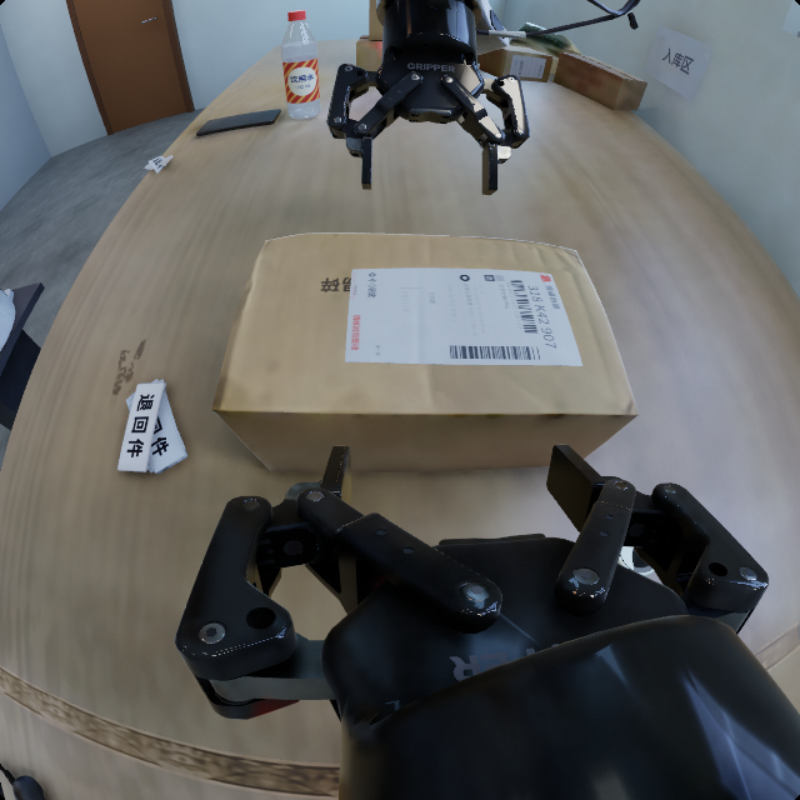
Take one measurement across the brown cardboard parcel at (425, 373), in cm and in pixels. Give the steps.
True size ≈ 16.2 cm
Opposite edges: (425, 235), (425, 471)
Apparent size = 471 - 235 = 236 px
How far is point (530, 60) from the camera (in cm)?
76.7
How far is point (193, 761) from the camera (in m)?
0.159
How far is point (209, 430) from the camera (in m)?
0.283
